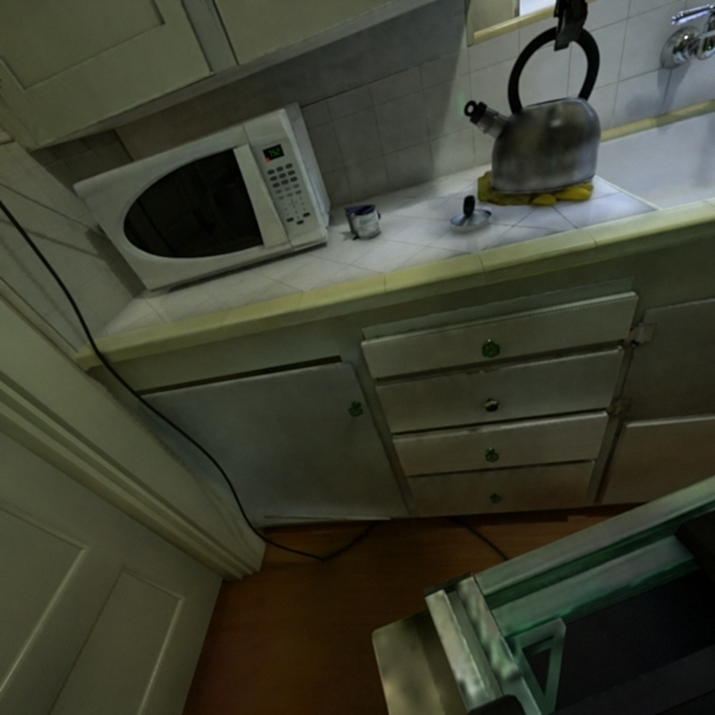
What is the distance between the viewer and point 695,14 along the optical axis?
666 millimetres

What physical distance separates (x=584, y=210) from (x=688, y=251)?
0.157 m

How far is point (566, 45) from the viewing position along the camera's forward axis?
0.559 meters

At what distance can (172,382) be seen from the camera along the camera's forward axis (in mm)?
765

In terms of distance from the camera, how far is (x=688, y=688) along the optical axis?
0.604ft

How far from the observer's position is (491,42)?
0.774m

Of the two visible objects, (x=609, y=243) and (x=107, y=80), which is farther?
(x=107, y=80)

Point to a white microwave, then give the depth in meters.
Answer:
(276, 193), 0.707 meters

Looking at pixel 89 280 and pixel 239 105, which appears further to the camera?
pixel 239 105

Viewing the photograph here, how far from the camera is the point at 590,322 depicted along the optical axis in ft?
1.888

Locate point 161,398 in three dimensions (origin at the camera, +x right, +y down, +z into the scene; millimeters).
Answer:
(-448, 93, 789)

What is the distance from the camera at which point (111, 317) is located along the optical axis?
32.13 inches

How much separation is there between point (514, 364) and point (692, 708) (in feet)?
1.673

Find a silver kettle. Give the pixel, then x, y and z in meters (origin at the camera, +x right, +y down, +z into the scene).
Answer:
(540, 149), at (0.320, -0.364, 0.602)

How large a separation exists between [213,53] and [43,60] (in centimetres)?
30.6

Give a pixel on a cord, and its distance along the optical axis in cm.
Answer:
(322, 559), 113.7 cm

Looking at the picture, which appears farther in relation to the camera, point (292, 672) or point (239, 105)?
point (292, 672)

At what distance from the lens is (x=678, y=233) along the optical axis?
47.7 cm

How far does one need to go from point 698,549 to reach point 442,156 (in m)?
0.964

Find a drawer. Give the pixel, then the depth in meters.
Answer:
(482,342), 0.616 meters

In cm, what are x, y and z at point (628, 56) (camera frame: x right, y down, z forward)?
(60.8, -67.5, 77.5)
